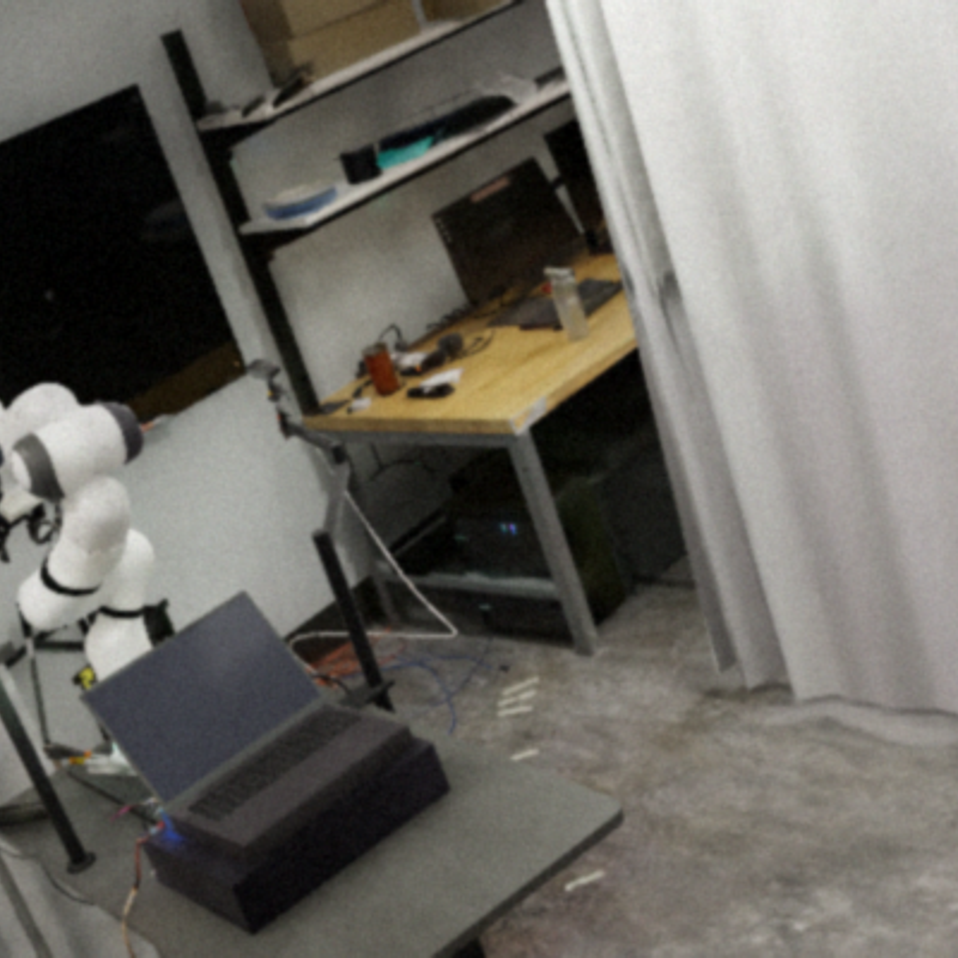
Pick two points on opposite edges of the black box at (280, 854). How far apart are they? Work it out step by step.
Physical size ~ 44.6 cm
Opposite edges: (177, 892), (445, 794)
Apparent size = sqrt((445 - 177)**2 + (892 - 794)**2) = 285 px
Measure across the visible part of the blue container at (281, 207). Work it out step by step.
Physical size ~ 22.3 cm
Opposite edges: (265, 214), (337, 186)
Apparent size = sqrt((337 - 265)**2 + (214 - 186)**2) = 77 px
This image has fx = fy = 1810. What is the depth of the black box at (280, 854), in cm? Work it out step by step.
Depth = focal length * physical size / apparent size = 1810 * 44.6 / 285 = 283.2 cm
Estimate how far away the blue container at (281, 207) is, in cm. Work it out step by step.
Depth = focal length * physical size / apparent size = 1810 * 22.3 / 77 = 524.2 cm
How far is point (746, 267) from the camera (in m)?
4.234
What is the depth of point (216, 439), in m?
5.483
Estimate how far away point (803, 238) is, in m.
4.091
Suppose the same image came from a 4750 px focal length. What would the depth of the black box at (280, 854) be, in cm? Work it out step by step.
Depth = focal length * physical size / apparent size = 4750 * 44.6 / 285 = 743.3 cm
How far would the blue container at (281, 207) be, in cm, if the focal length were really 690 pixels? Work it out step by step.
Depth = focal length * physical size / apparent size = 690 * 22.3 / 77 = 199.8 cm
